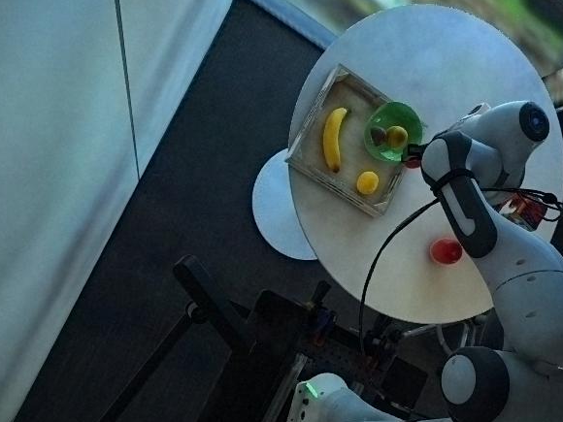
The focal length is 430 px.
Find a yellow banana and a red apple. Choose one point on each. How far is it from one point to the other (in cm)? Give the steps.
Yellow banana: at (333, 135), depth ≈ 111.1 cm
Red apple: at (443, 254), depth ≈ 117.5 cm
Gap in the image plane ≈ 43.9 cm
Depth gap = 117.5 − 111.1 = 6.4 cm
Total distance = √(gap in the image plane² + depth gap²) = √(43.9² + 6.4²) = 44.4 cm
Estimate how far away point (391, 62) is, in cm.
119.7
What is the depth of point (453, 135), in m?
0.740
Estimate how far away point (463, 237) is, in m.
0.676
